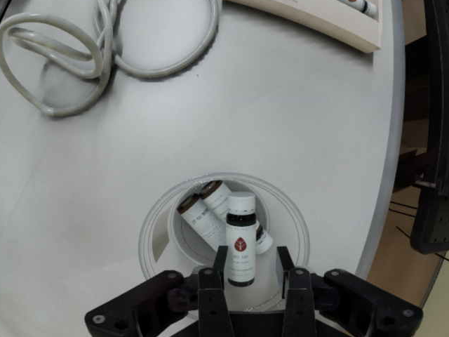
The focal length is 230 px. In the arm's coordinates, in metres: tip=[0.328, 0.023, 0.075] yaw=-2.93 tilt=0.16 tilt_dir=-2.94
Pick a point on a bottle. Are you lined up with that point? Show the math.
Bottle: pixel (236, 235)
Spot straight below the gripper: (249, 250)
Gap right in the image ≈ -0.010 m
Gap up in the image ≈ 0.013 m
Image right, in the arm's axes = (cos(yaw), sin(yaw)) = (cos(-2.93), sin(-2.93)) = (-0.978, -0.210)
Image up, in the arm's axes = (-sin(yaw), cos(yaw)) = (0.210, -0.978)
Move = gap right × image right + gap up × image up = -0.010 × (-0.978, -0.210) + 0.013 × (0.210, -0.978) = (0.013, -0.011) m
Target = tip + move = (0.328, 0.023) + (0.013, -0.011) = (0.341, 0.012) m
Length of the move = √(0.013² + (-0.011)²) = 0.017 m
Lined up (within 0.02 m)? 0.017 < 0.02, so yes
